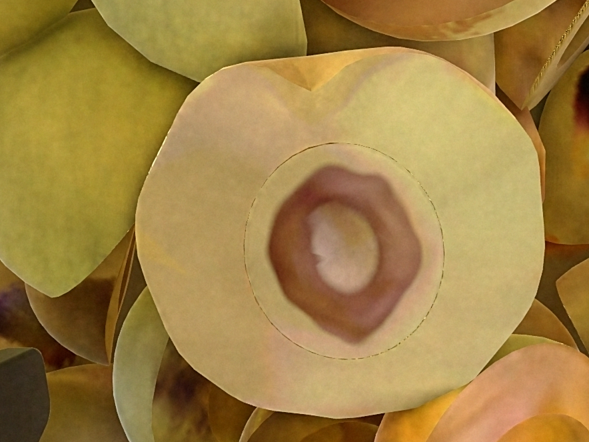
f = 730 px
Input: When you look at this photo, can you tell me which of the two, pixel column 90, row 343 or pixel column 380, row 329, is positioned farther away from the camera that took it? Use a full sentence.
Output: Of pixel column 90, row 343 and pixel column 380, row 329, the one with the larger depth is pixel column 90, row 343.
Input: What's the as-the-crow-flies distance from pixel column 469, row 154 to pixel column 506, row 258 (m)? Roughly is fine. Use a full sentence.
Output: The estimated distance from pixel column 506, row 258 to pixel column 469, row 154 is 0.02 m.
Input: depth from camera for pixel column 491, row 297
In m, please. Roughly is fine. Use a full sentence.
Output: Pixel column 491, row 297 sits 0.12 m from the camera.
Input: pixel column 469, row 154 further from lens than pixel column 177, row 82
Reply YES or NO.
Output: NO.
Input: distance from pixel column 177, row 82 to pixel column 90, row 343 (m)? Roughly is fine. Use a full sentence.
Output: The direct distance between pixel column 177, row 82 and pixel column 90, row 343 works out to 0.08 m.
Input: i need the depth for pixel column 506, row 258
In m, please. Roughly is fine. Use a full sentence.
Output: The photo places pixel column 506, row 258 at a depth of 0.12 m.
